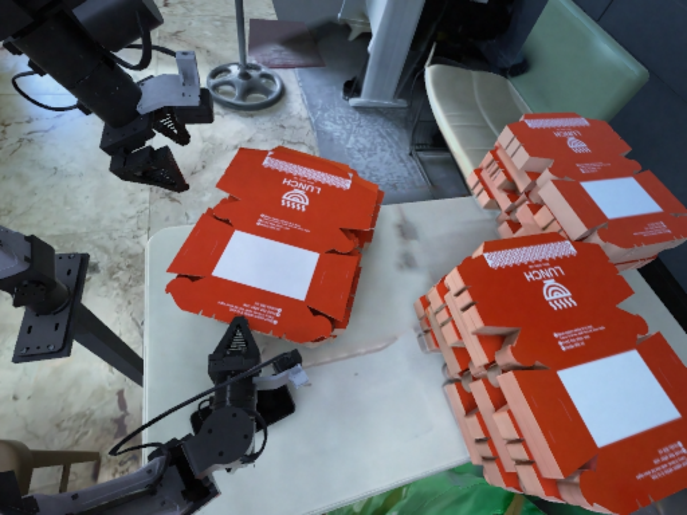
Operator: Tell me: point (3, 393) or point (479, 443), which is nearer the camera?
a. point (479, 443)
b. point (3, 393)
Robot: a
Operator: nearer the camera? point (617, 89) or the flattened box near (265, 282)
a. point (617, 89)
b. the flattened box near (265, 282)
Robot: b
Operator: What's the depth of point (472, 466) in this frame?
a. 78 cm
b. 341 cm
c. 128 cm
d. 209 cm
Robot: c
